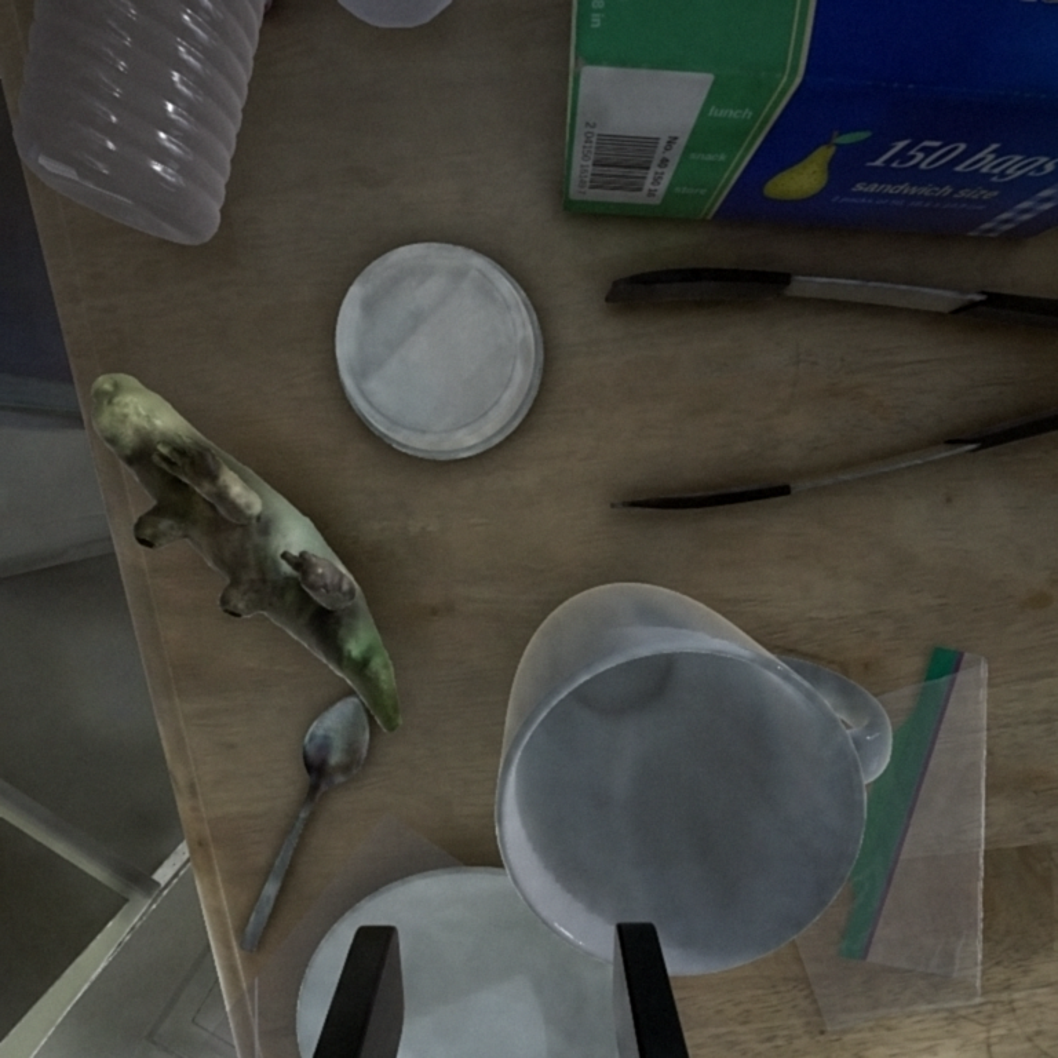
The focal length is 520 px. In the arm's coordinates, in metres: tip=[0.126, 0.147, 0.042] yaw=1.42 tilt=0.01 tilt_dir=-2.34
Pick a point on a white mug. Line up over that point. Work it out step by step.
White mug: at (725, 813)
Where the gripper would land: (520, 727)
Gap right in the image ≈ 0.070 m
Gap up in the image ≈ -0.028 m
Image right, in the arm's axes = (cos(yaw), sin(yaw)) = (cos(1.42), sin(1.42)) = (0.150, 0.989)
Image up, in the arm's axes = (-sin(yaw), cos(yaw)) = (-0.989, 0.150)
Move = gap right × image right + gap up × image up = 0.070 × (0.150, 0.989) + (-0.028) × (-0.989, 0.150) = (0.038, 0.065) m
Goal = tip + move = (0.126, 0.147) + (0.038, 0.065) = (0.164, 0.212) m
Length of the move = √(0.038² + 0.065²) = 0.075 m
Lined up already (within 0.02 m)? 0.075 ≥ 0.02, so no
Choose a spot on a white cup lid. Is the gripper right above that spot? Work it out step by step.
White cup lid: at (462, 354)
Where the gripper would land: (520, 727)
Gap right in the image ≈ -0.024 m
Gap up in the image ≈ 0.134 m
Image right, in the arm's axes = (cos(yaw), sin(yaw)) = (cos(1.42), sin(1.42)) = (0.150, 0.989)
Image up, in the arm's axes = (-sin(yaw), cos(yaw)) = (-0.989, 0.150)
Move = gap right × image right + gap up × image up = -0.024 × (0.150, 0.989) + 0.134 × (-0.989, 0.150) = (-0.136, -0.004) m
Goal = tip + move = (0.126, 0.147) + (-0.136, -0.004) = (-0.010, 0.143) m
Length of the move = √((-0.136)² + (-0.004)²) = 0.136 m
Lined up (within 0.02 m)? 0.136 ≥ 0.02, so no
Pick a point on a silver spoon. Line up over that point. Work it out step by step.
Silver spoon: at (338, 734)
Where the gripper would land: (520, 727)
Gap right in the image ≈ -0.089 m
Gap up in the image ≈ -0.039 m
Image right, in the arm's axes = (cos(yaw), sin(yaw)) = (cos(1.42), sin(1.42)) = (0.150, 0.989)
Image up, in the arm's axes = (-sin(yaw), cos(yaw)) = (-0.989, 0.150)
Move = gap right × image right + gap up × image up = -0.089 × (0.150, 0.989) + (-0.039) × (-0.989, 0.150) = (0.025, -0.094) m
Goal = tip + move = (0.126, 0.147) + (0.025, -0.094) = (0.151, 0.053) m
Length of the move = √(0.025² + (-0.094)²) = 0.097 m
Lined up already (within 0.02 m)? 0.097 ≥ 0.02, so no
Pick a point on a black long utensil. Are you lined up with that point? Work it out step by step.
Black long utensil: at (650, 288)
Where the gripper would land: (520, 727)
Gap right in the image ≈ 0.050 m
Gap up in the image ≈ 0.159 m
Image right, in the arm's axes = (cos(yaw), sin(yaw)) = (cos(1.42), sin(1.42)) = (0.150, 0.989)
Image up, in the arm's axes = (-sin(yaw), cos(yaw)) = (-0.989, 0.150)
Move = gap right × image right + gap up × image up = 0.050 × (0.150, 0.989) + 0.159 × (-0.989, 0.150) = (-0.150, 0.073) m
Goal = tip + move = (0.126, 0.147) + (-0.150, 0.073) = (-0.024, 0.220) m
Length of the move = √((-0.150)² + 0.073²) = 0.167 m
Lined up (within 0.02 m)? 0.167 ≥ 0.02, so no
